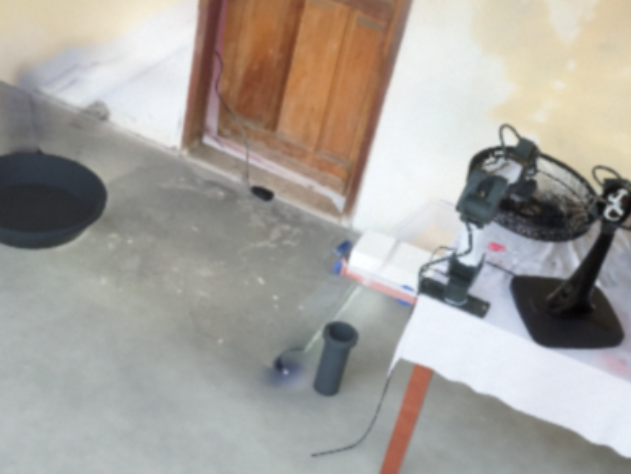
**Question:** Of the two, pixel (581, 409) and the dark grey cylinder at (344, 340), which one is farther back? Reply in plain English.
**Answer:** The dark grey cylinder at (344, 340), I'd say.

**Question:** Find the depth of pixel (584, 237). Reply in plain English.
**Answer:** Depth: 334 centimeters.

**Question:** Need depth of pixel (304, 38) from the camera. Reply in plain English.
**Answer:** The camera is 430 centimeters from pixel (304, 38).

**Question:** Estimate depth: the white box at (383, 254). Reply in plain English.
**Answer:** I'd estimate 413 centimeters.

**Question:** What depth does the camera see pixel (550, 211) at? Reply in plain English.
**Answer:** The depth is 338 centimeters.

